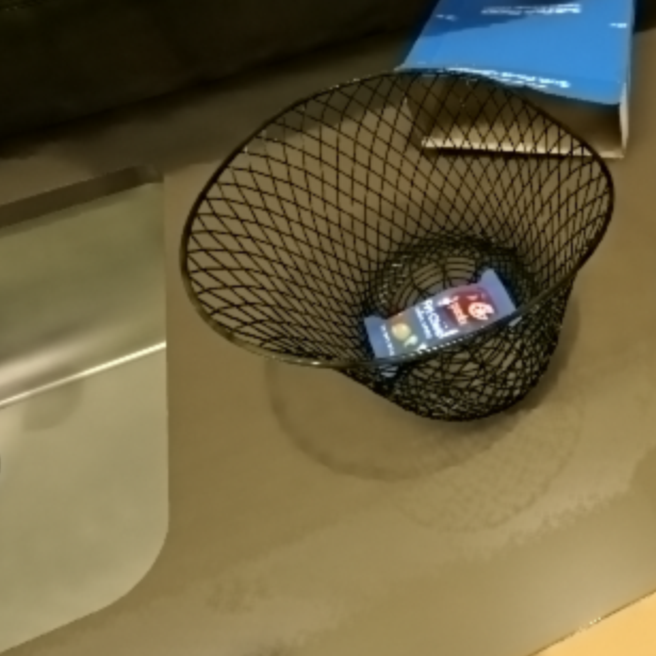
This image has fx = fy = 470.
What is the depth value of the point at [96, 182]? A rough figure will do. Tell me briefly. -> 22 inches.
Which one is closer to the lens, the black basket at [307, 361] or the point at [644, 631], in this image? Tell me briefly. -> The black basket at [307, 361] is closer to the camera.
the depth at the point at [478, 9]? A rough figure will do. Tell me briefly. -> Approximately 17 inches.
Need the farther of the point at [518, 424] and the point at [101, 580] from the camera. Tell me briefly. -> My answer is the point at [101, 580].
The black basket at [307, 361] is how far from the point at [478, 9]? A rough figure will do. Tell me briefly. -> It's about 17 inches.
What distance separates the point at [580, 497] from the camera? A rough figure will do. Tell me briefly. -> That's 8 inches.
